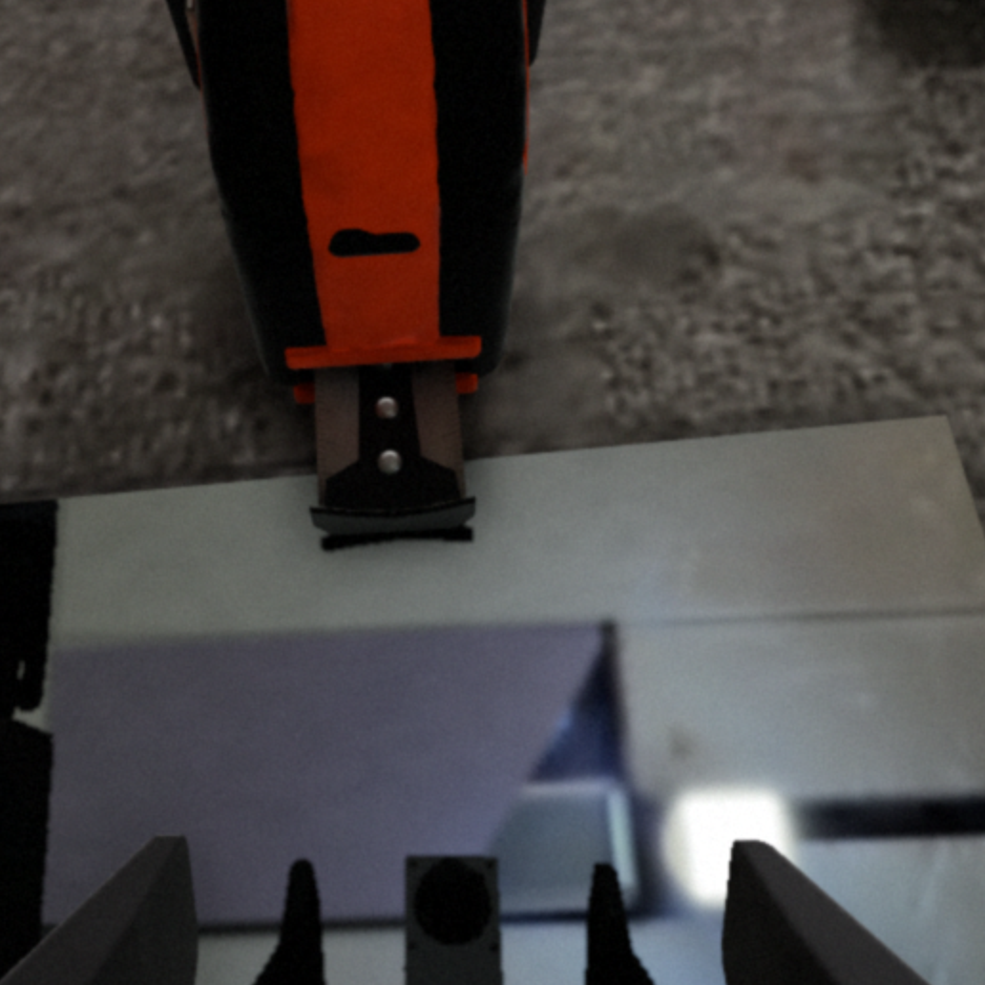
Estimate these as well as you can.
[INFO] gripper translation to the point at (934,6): 86mm to the right, 70mm up, 138mm forward
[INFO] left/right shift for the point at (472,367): 3mm to the right
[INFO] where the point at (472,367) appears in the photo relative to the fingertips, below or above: above
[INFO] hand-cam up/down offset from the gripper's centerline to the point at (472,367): 22mm up
